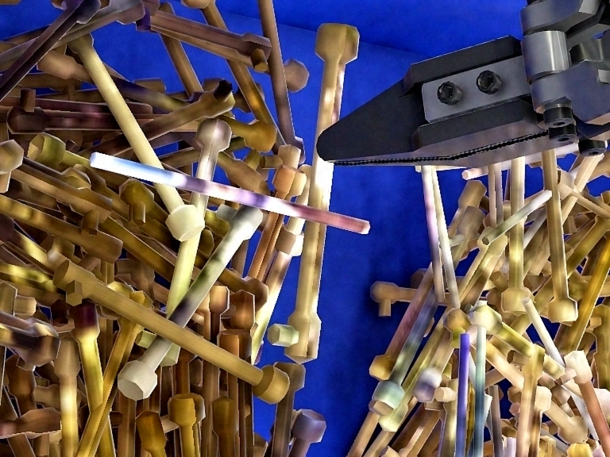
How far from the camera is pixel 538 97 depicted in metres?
0.392

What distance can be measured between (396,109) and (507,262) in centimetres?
25.2

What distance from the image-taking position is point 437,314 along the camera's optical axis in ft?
2.465

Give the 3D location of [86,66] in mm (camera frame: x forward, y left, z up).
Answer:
(580, 70, 52)

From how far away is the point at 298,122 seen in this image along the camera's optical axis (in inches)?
28.17

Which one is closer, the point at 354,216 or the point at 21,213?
the point at 21,213

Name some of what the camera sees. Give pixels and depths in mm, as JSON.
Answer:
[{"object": "mottled knobbed rod", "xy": [36, 344], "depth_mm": 483}, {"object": "brown knobbed rod", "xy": [85, 282], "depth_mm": 529}]

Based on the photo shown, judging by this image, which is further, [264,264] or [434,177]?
[434,177]

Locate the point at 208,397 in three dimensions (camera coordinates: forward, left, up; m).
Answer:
(0.571, 0.030, -0.053)

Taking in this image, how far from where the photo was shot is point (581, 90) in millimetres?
384

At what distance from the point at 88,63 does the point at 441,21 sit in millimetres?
186

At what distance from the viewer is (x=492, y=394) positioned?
64.4 cm

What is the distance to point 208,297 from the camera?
57.0cm

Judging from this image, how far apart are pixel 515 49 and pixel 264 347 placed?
0.303m

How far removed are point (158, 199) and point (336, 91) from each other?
0.472ft

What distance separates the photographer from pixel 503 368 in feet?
2.190

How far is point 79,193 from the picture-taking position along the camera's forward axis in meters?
0.534
